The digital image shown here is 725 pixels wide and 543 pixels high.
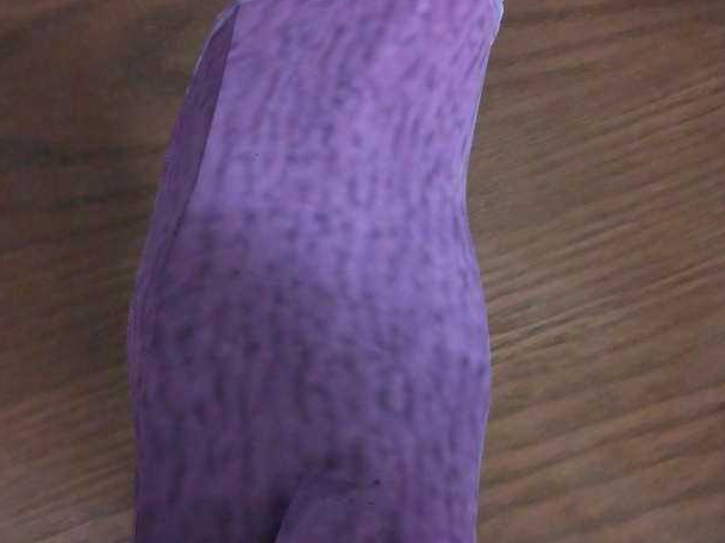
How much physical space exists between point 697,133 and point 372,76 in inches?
11.66

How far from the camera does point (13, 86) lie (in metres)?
0.341

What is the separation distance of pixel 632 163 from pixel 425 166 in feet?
0.887

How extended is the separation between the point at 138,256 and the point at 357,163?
0.723 feet

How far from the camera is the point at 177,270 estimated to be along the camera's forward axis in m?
0.118

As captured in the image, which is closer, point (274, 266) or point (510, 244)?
point (274, 266)

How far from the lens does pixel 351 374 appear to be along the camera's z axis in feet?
0.340

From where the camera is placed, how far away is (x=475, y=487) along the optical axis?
4.14 inches

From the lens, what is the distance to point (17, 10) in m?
0.352

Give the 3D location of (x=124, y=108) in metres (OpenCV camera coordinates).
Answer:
(-0.092, -0.063, 0.345)

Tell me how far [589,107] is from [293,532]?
0.325 metres

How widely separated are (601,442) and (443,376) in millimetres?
238

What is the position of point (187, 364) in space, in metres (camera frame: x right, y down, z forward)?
(-0.021, 0.011, 0.109)

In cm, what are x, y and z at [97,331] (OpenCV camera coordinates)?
(-9.3, 2.1, 31.4)

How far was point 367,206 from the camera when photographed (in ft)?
0.392

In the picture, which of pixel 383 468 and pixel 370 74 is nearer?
pixel 383 468

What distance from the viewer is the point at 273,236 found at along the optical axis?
116mm

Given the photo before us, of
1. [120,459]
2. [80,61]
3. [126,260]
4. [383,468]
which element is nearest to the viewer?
[383,468]

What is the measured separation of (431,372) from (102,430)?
220 millimetres

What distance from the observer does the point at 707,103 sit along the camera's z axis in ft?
1.278

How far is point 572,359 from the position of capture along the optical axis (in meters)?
0.339

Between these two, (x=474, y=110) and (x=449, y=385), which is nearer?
(x=449, y=385)

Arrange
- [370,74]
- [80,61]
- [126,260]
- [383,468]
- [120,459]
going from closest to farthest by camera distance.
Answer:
[383,468]
[370,74]
[120,459]
[126,260]
[80,61]
